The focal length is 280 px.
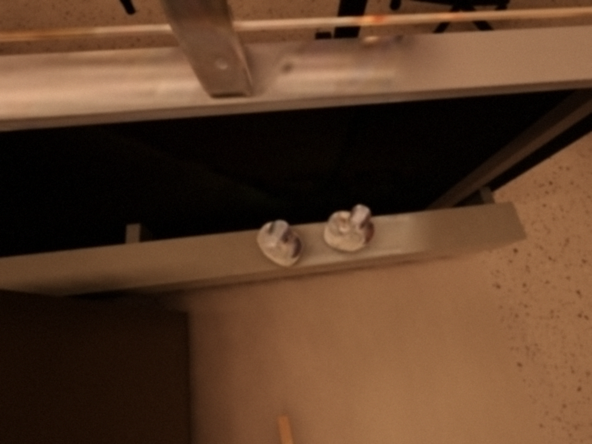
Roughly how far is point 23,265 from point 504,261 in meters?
1.465

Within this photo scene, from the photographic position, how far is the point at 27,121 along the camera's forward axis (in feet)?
0.887

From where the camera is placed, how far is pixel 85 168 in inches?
16.51

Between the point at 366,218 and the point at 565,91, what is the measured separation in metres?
0.328

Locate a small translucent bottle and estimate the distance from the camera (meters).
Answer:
(285, 240), 0.500 meters

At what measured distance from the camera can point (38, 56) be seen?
11.50 inches

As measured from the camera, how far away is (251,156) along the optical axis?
0.450m

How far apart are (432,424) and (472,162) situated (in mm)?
840

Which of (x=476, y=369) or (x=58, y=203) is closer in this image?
(x=58, y=203)

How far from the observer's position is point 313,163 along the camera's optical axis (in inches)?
19.46

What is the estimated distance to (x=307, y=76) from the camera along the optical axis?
29.9 cm

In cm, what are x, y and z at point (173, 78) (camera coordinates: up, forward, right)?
(14.7, 28.9, -12.6)

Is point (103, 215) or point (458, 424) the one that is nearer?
point (103, 215)

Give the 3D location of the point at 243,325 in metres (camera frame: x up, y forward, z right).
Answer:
(-0.358, 0.974, -0.180)

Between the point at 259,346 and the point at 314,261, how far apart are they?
50.9 cm

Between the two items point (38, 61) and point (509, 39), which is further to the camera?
point (509, 39)

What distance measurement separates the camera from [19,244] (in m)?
0.658

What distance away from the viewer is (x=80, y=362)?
1.330ft
